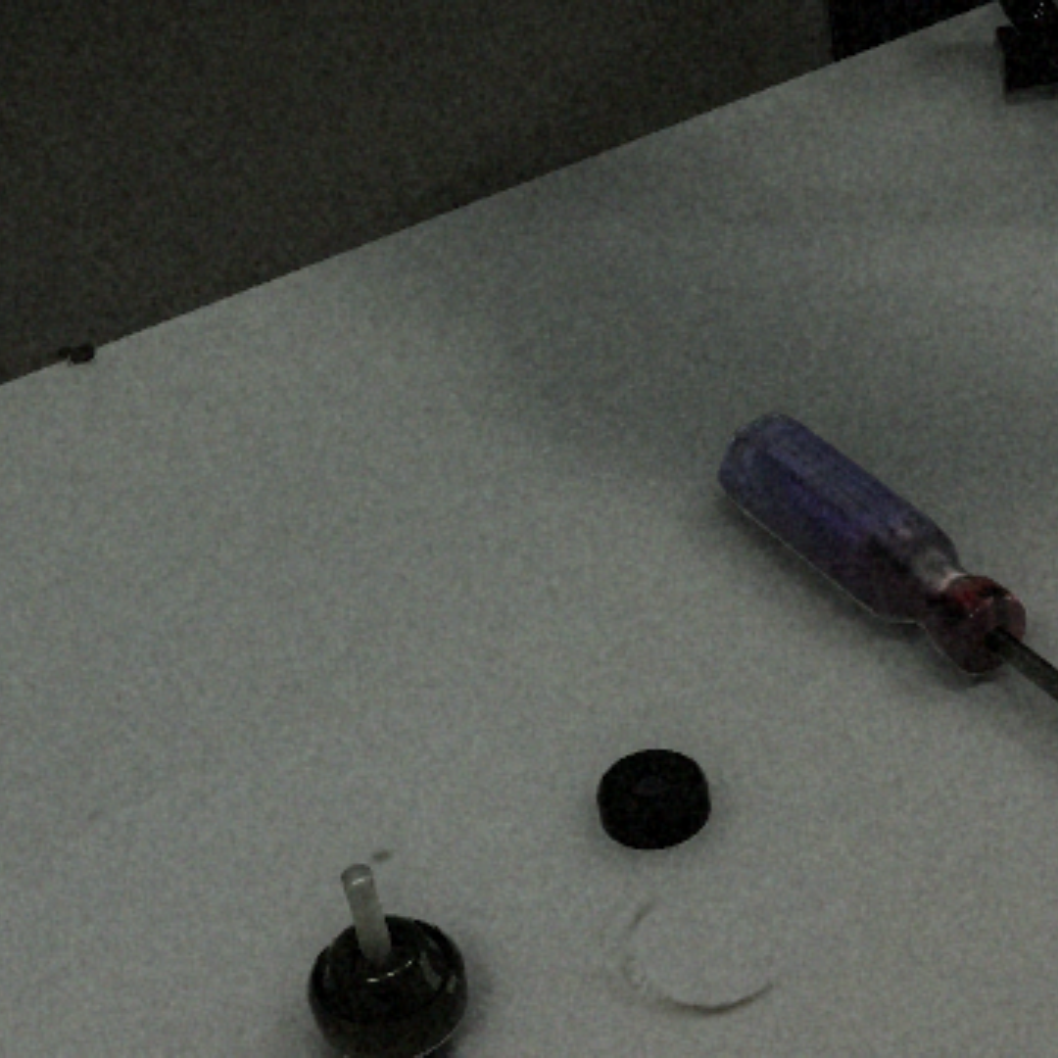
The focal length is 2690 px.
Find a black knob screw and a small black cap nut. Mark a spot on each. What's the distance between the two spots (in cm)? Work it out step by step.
Black knob screw: at (418, 1003), depth ≈ 44.7 cm
Small black cap nut: at (639, 803), depth ≈ 48.2 cm
Difference in the image plane ≈ 4.9 cm
Depth difference = 48.2 − 44.7 = 3.5 cm
Distance = √(difference in the image plane² + depth difference²) = √(4.9² + 3.5²) = 6.0 cm
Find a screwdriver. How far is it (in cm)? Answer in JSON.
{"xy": [859, 521], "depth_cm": 51.5}
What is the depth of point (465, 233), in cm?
66.5
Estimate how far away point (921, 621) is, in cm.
50.6
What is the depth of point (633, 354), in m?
0.610
